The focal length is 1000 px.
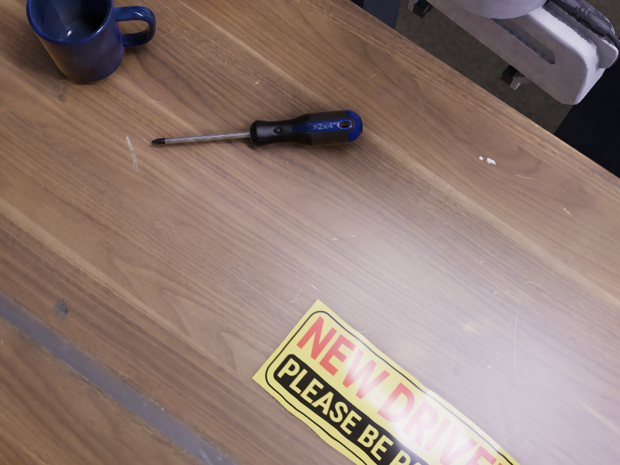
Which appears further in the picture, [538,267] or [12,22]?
[12,22]

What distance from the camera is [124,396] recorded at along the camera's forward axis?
96.3 cm

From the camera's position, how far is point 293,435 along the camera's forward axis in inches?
37.59

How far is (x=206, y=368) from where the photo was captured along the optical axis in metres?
0.97

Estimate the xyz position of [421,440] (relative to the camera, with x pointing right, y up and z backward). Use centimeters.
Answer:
(10.6, -19.7, -95.2)

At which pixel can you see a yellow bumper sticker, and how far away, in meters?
(321, 362), 0.969 meters

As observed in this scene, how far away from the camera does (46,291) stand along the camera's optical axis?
989 mm

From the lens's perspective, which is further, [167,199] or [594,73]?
[167,199]

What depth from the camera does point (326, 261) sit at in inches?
39.39

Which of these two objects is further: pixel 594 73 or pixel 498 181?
pixel 498 181

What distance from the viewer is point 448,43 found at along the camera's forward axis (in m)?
2.02

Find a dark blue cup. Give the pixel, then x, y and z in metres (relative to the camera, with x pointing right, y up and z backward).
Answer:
[82, 27], at (-0.239, 0.216, -1.057)

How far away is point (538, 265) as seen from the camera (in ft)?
3.29

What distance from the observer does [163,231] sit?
1007mm

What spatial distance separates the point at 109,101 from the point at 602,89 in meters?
0.69

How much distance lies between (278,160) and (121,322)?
226 millimetres

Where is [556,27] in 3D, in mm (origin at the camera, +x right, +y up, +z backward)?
(163, 136, -666)

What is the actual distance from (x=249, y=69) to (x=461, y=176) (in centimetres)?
24.8

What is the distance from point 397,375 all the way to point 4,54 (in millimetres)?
527
